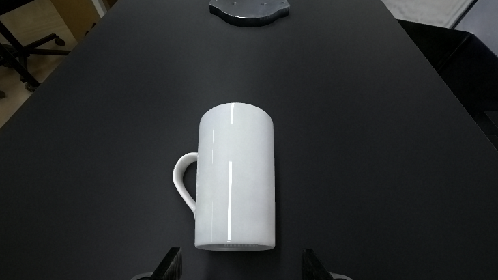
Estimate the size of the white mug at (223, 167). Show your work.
True span ≈ 13.6 cm
Edges: (223, 103), (223, 250)
Span in pixels = 250 − 103 = 147 px
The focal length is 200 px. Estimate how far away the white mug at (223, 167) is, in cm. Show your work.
Depth = focal length × true span / span in pixels = 200 × 13.6 / 147 = 18.5 cm
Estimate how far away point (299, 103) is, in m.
0.32
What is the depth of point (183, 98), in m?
0.33
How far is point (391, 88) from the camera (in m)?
0.34
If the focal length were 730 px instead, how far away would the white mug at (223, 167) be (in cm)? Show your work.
Depth = focal length × true span / span in pixels = 730 × 13.6 / 147 = 67.5 cm
